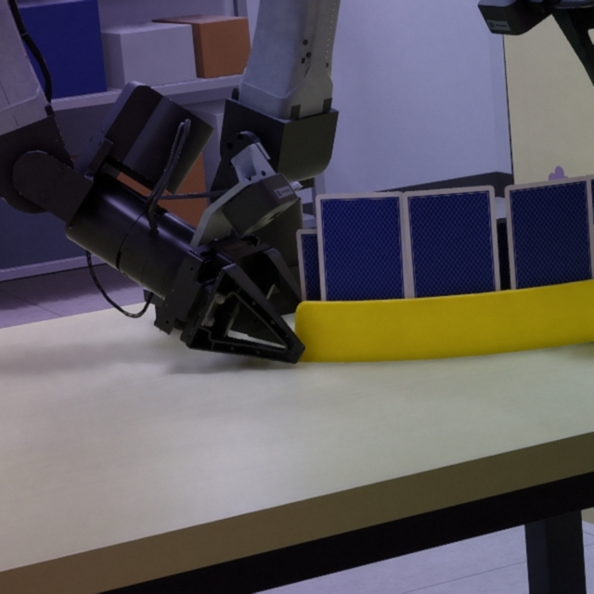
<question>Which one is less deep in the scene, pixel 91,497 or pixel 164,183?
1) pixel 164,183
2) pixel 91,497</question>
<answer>2) pixel 91,497</answer>
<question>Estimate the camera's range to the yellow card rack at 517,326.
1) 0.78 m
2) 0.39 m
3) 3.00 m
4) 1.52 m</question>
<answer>4) 1.52 m</answer>
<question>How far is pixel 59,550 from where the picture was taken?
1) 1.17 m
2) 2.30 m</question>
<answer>1) 1.17 m</answer>
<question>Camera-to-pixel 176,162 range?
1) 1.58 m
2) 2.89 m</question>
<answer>1) 1.58 m</answer>
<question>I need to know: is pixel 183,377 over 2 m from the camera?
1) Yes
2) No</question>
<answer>2) No</answer>
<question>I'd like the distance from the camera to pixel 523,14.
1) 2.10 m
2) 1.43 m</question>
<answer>2) 1.43 m</answer>
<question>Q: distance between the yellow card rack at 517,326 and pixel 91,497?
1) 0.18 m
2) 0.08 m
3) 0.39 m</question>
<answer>3) 0.39 m</answer>
